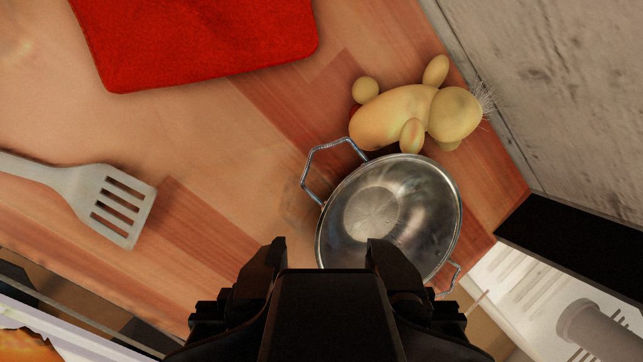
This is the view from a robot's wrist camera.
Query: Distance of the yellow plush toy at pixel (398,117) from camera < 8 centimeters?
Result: no
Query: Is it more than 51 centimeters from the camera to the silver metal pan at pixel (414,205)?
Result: no
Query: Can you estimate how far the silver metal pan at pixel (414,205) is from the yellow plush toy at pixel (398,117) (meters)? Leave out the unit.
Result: 0.068
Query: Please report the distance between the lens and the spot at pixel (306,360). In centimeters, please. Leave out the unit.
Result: 5.5
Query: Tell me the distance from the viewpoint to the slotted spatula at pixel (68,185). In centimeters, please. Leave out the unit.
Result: 15.0
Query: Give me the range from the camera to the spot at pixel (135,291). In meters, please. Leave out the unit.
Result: 0.177
